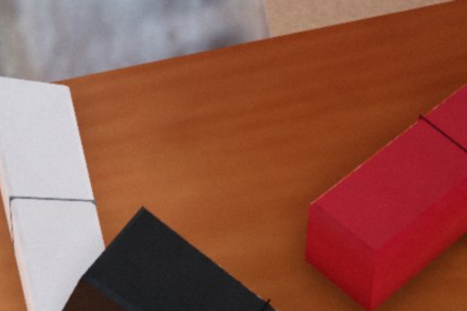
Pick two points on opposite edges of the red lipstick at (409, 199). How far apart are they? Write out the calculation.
True size ≈ 4.4 cm
Opposite edges: (322, 273), (463, 154)
Apparent size = √((463 − 322)² + (273 − 154)²) = 185 px
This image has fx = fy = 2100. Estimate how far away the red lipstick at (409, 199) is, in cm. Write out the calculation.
Depth = focal length × true size / apparent size = 2100 × 4.4 / 185 = 49.9 cm
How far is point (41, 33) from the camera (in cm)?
61.9
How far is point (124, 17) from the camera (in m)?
0.622
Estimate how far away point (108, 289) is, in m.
0.445
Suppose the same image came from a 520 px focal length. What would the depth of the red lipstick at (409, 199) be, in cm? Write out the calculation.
Depth = focal length × true size / apparent size = 520 × 4.4 / 185 = 12.4 cm
